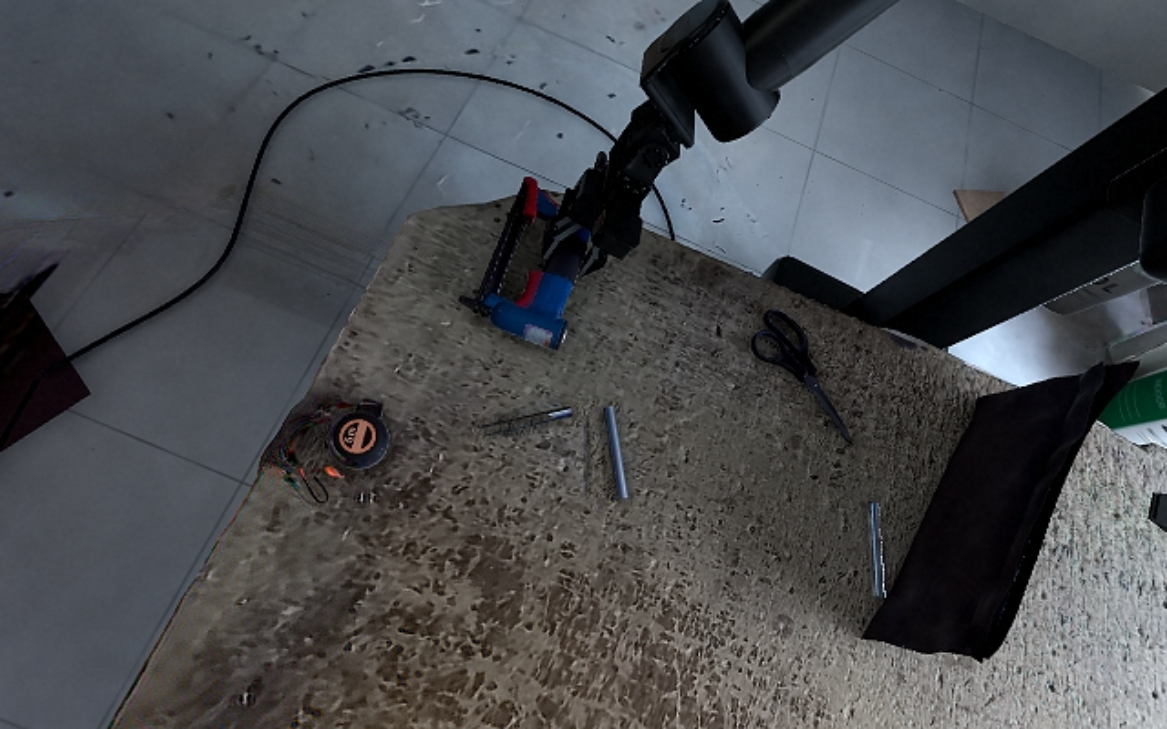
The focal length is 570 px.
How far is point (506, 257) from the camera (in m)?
0.763
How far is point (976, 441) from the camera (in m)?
0.817
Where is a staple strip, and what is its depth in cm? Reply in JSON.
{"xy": [877, 565], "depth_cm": 76.5}
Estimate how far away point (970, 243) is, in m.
1.165
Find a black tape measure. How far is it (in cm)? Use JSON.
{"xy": [352, 432], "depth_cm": 65.5}
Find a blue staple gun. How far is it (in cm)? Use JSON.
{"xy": [557, 270], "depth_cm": 76.6}
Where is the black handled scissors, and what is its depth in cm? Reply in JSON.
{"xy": [799, 365], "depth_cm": 83.1}
